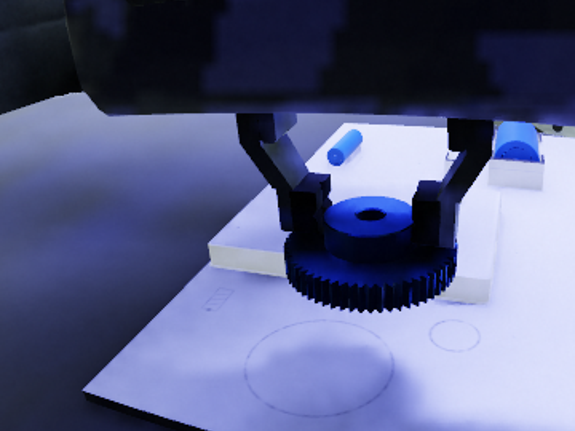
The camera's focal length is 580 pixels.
the large blue cylinder located at <518, 134> depth value: 38 cm
farther from lens, pixel <82, 351> or pixel <11, 292>: pixel <11, 292>
depth separation pixel <412, 283> to pixel <540, 272>: 10 cm
lens-to-pixel <305, 353> distance: 24 cm
measured depth of pixel <376, 401>: 21 cm
distance camera to pixel <404, 313>: 26 cm
